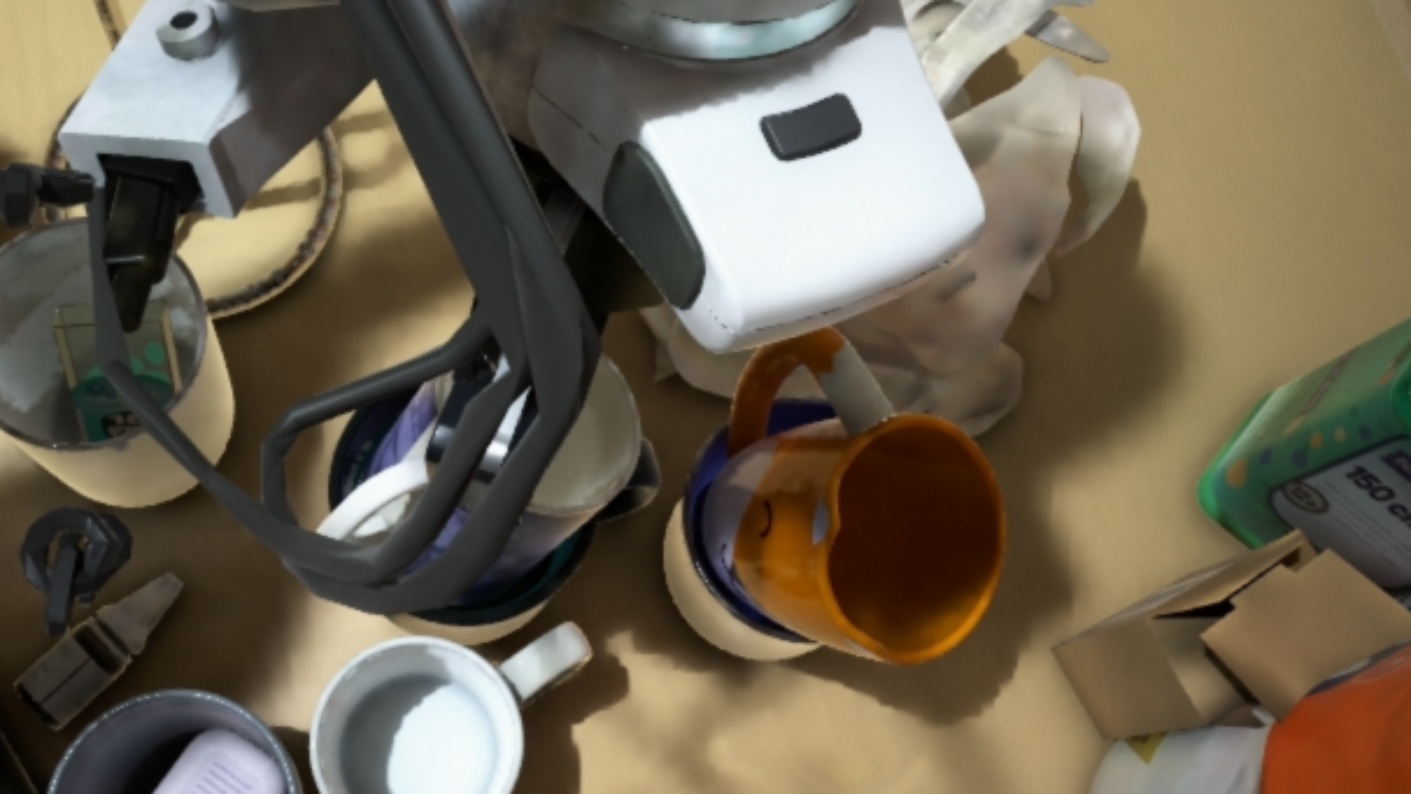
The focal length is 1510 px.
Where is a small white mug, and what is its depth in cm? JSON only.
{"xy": [413, 706], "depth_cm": 62.8}
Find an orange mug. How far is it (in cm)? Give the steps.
Location: (881, 518)
Endpoints: (731, 419), (979, 617)
Span in pixels = sqrt((979 - 731)^2 + (617 - 419)^2) = 317 px
Physical span ≈ 11.5 cm
Distance from the camera = focal length * physical span / span in pixels = 1510 * 11.5 / 317 = 54.8 cm
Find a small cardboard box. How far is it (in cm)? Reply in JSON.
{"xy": [1125, 667], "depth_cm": 60.1}
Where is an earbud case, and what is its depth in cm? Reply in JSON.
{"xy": [215, 783], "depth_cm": 59.3}
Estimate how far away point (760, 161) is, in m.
0.284
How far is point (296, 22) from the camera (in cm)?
31.7
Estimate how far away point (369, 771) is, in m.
0.619
